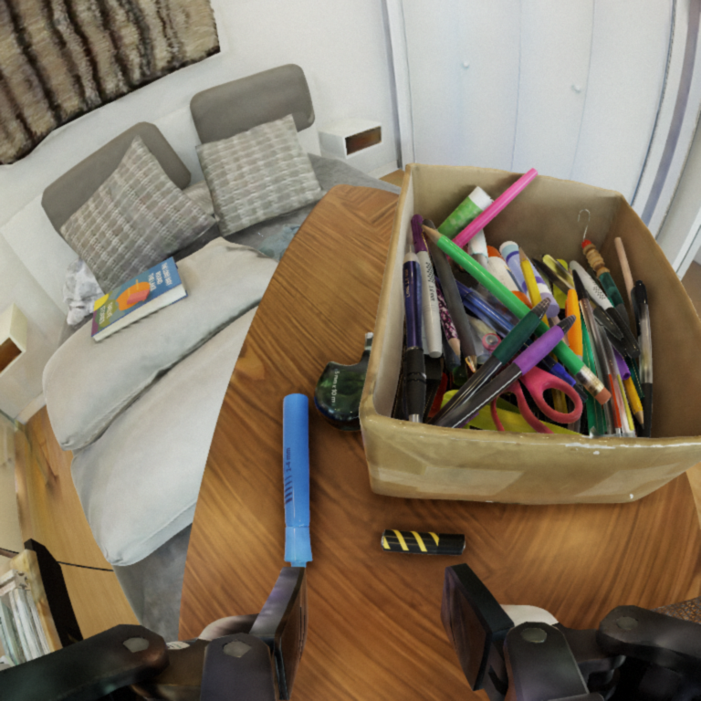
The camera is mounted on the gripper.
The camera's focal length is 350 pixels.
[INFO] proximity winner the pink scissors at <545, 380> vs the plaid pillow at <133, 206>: pink scissors
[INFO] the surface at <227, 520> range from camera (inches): 8.2
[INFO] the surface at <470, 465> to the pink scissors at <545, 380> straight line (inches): 3.2
